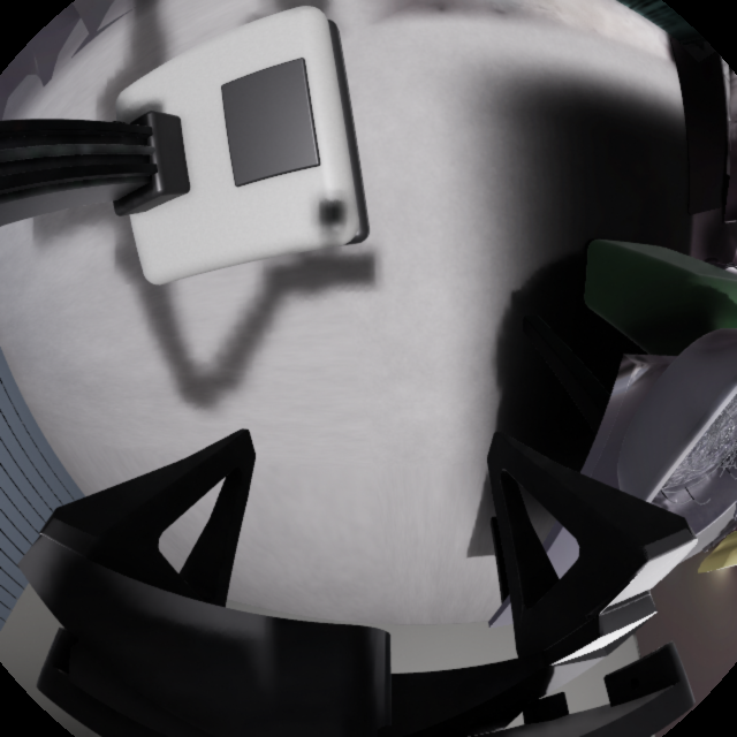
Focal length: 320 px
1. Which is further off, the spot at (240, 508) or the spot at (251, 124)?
The spot at (251, 124).
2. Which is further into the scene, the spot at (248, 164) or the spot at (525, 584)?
The spot at (248, 164).
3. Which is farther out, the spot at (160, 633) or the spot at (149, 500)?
The spot at (149, 500).
